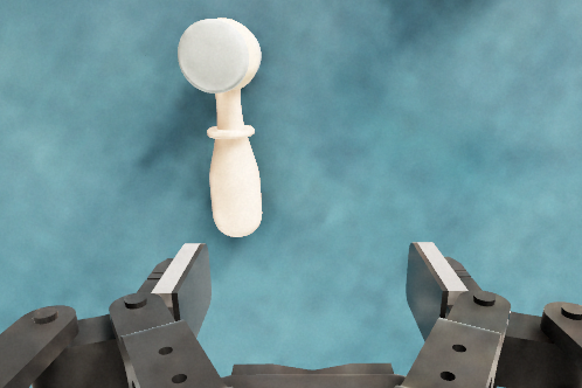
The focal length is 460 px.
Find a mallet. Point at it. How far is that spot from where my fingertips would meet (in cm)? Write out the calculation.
Where the fingertips would meet: pixel (308, 269), depth ≈ 15.6 cm
Mallet: pixel (209, 64), depth ≈ 21.7 cm
Forward = object depth - fingertip depth = 21.7 - 15.6 = 6.1 cm
Right of the fingertips ≈ -4.7 cm
Down from the fingertips ≈ -9.1 cm
Straight-line distance = √(forward² + right² + down²) = √(6.1² + (-4.7)² + (-9.1)²) = 11.9 cm
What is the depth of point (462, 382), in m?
0.075
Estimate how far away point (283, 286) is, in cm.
30.7
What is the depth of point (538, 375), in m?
0.106
